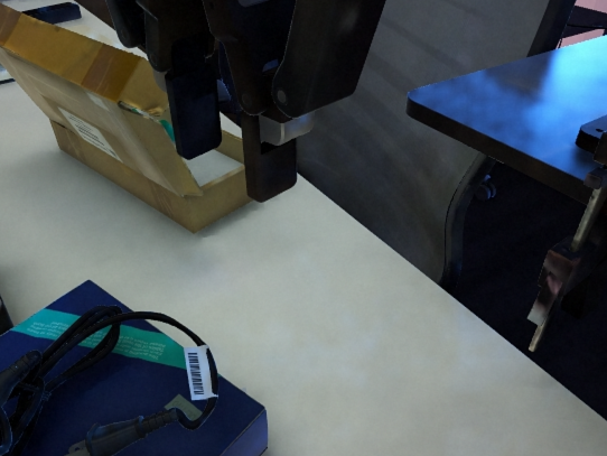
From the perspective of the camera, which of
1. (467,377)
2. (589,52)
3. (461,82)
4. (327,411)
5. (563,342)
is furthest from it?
(563,342)

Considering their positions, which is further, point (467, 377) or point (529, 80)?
point (529, 80)

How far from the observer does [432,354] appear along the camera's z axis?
428mm

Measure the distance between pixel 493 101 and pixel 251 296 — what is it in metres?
0.273

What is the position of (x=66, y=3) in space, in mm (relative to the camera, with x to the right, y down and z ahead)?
(-493, -466, 1122)

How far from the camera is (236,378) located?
0.404 m

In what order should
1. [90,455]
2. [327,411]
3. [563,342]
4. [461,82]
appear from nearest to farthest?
[90,455], [327,411], [461,82], [563,342]

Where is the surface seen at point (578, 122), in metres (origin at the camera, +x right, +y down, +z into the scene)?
(0.224, -0.086, 0.440)

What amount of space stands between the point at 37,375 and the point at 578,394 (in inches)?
52.33

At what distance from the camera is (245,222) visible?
1.856 ft

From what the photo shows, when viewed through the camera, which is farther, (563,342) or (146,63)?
(563,342)

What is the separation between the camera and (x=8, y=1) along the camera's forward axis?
123.0 cm

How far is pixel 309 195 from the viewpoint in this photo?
0.611 metres

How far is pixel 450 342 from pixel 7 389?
0.319 metres

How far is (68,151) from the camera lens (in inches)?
26.12

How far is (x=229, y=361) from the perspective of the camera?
0.417 m

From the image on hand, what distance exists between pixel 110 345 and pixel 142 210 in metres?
0.257

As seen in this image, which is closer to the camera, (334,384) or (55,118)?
(334,384)

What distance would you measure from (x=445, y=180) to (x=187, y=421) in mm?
516

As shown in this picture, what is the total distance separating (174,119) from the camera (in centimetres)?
22.6

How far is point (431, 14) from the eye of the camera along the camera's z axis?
746 mm

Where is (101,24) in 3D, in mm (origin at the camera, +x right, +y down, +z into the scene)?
(-417, -420, 1112)

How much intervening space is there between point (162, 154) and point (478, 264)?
4.660ft
